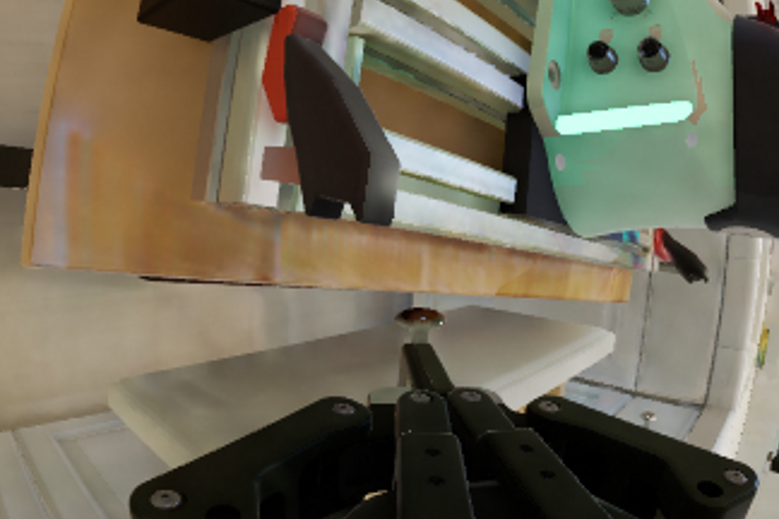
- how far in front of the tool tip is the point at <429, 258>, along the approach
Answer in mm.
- 130mm
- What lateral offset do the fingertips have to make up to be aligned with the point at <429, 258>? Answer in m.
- 0.028m to the right
